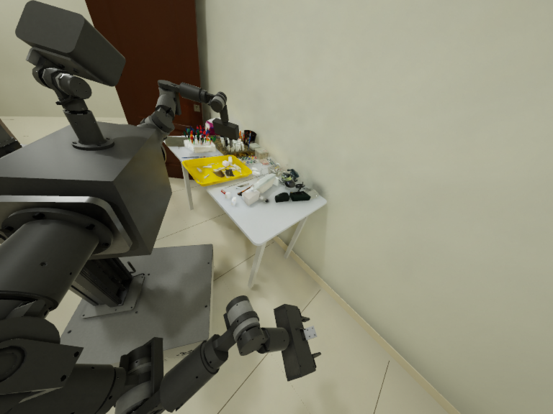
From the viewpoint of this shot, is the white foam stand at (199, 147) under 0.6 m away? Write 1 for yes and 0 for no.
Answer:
0
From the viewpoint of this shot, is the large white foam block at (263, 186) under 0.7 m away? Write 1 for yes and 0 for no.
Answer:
0
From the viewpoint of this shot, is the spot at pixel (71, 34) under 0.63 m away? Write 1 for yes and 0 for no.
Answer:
1
